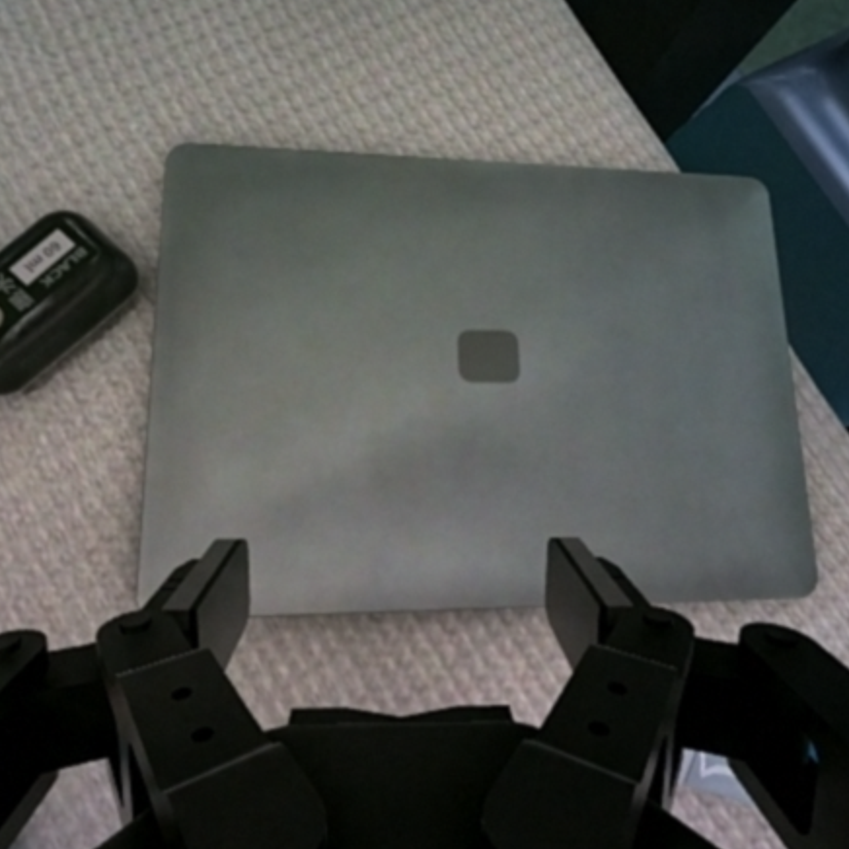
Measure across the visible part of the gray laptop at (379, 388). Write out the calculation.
True size ≈ 30.3 cm
Edges: (150, 375), (798, 414)
Apparent size = √((798 - 150)² + (414 - 375)²) = 649 px
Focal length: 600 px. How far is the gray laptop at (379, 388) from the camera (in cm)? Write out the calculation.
Depth = focal length × true size / apparent size = 600 × 30.3 / 649 = 28.0 cm
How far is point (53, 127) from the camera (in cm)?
28.8
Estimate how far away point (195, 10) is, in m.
0.309
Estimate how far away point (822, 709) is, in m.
0.083
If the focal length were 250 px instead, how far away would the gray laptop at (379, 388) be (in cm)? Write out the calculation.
Depth = focal length × true size / apparent size = 250 × 30.3 / 649 = 11.7 cm
